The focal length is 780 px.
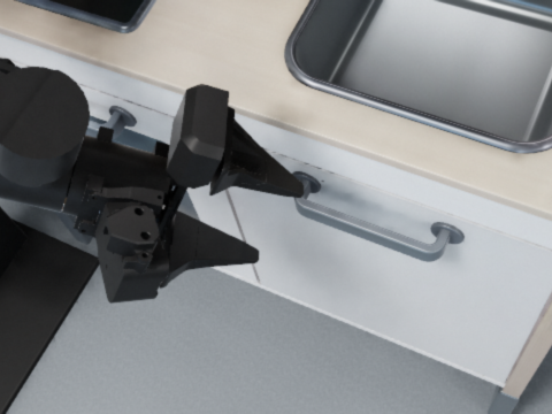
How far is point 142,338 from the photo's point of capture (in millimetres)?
1126

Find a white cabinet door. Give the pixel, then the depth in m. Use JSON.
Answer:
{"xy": [420, 303], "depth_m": 0.804}

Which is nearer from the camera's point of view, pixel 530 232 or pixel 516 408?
pixel 530 232

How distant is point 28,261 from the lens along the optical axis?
1.192 m

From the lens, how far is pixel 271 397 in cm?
106.5

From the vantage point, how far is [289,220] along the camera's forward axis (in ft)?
2.533

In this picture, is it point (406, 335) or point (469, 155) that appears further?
point (406, 335)

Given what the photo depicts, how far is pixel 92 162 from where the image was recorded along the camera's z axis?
1.715ft

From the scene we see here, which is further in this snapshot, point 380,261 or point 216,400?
point 216,400

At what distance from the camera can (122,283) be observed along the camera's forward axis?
498mm

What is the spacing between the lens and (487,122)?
665 mm

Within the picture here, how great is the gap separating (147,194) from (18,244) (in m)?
0.740

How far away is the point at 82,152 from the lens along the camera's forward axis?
0.523 metres

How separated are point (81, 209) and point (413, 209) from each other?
0.266 meters

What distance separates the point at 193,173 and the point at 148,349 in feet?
2.214

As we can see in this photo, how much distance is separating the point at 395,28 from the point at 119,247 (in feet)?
1.210

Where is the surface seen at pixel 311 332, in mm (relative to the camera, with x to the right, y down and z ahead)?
(49, 178, 1101)

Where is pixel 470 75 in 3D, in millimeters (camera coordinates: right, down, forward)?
(172, -116, 690)
